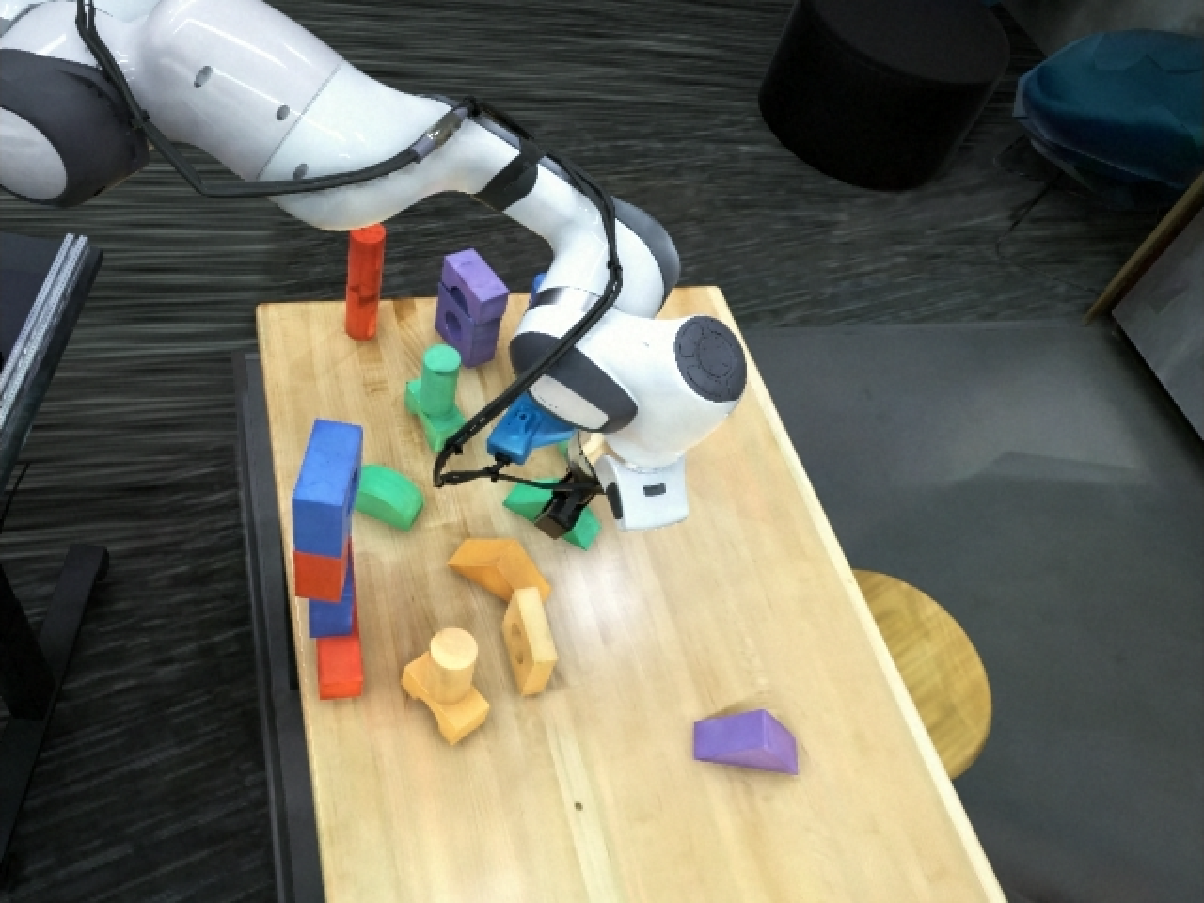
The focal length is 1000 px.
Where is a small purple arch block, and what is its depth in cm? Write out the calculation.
Location: (467, 277)
Edges: (451, 255), (499, 315)
Apparent span = √((499 - 451)² + (315 - 255)²) = 77 px
Actual span ≈ 8.5 cm
Distance from the camera = focal length · actual span / apparent span = 1000 · 8.5 / 77 = 110.4 cm
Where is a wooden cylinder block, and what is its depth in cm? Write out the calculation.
Location: (448, 672)
Edges: (427, 663), (473, 669)
Apparent span = √((473 - 427)² + (669 - 663)²) = 46 px
Actual span ≈ 3.9 cm
Distance from the camera = focal length · actual span / apparent span = 1000 · 3.9 / 46 = 84.8 cm
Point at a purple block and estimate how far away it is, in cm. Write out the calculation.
Location: (461, 326)
Edges: (436, 311), (495, 349)
Apparent span = √((495 - 436)² + (349 - 311)²) = 70 px
Actual span ≈ 8.4 cm
Distance from the camera = focal length · actual span / apparent span = 1000 · 8.4 / 70 = 120.0 cm
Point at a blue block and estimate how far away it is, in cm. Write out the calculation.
Location: (311, 503)
Edges: (311, 554), (341, 421)
Apparent span = √((341 - 311)² + (554 - 421)²) = 136 px
Actual span ≈ 10.5 cm
Distance from the camera = focal length · actual span / apparent span = 1000 · 10.5 / 136 = 77.2 cm
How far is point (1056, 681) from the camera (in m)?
2.294
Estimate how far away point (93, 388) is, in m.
2.177
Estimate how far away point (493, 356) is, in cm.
118.4
